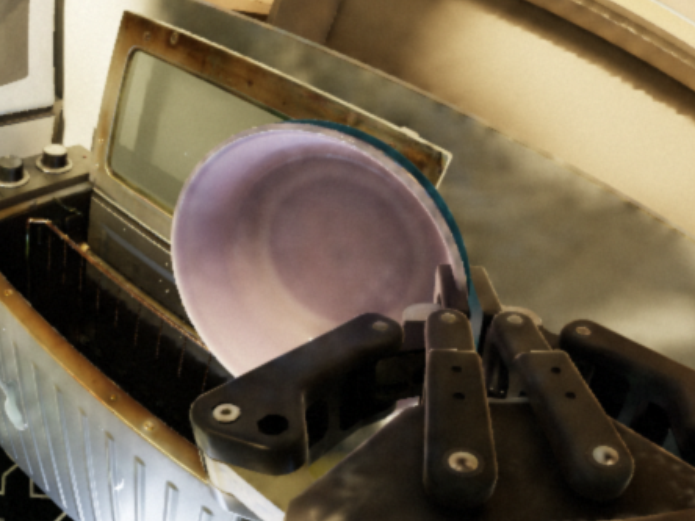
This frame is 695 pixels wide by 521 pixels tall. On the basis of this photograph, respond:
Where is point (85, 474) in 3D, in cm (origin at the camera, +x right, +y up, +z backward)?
(-23.2, -19.0, -35.6)

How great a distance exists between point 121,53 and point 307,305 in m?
0.361

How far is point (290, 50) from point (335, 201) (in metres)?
0.285

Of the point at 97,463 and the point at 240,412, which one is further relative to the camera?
the point at 97,463

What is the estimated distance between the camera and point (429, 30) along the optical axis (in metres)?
0.562

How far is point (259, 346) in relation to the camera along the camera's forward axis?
0.209m

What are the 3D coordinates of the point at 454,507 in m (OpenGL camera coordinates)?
(0.016, -0.040, -0.069)

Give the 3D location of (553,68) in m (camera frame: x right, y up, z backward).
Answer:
(0.250, 0.235, -0.520)

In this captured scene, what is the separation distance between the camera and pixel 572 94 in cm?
52.3

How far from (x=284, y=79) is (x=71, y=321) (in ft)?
1.396

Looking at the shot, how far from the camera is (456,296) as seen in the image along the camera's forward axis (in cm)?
14.2

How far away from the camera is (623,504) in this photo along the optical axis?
6.7 centimetres

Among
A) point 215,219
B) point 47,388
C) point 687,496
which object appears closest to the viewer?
point 687,496

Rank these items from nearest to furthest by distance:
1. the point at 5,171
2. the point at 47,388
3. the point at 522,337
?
the point at 522,337 < the point at 47,388 < the point at 5,171

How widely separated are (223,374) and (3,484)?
429mm

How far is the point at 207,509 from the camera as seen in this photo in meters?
0.281

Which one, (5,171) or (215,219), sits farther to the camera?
(5,171)

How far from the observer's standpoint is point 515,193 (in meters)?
0.384

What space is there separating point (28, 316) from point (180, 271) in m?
0.216

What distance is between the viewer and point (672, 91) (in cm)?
46.9

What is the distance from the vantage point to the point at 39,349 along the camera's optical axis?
0.301 metres

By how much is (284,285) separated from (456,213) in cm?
23.7

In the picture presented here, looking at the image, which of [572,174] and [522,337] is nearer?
[522,337]
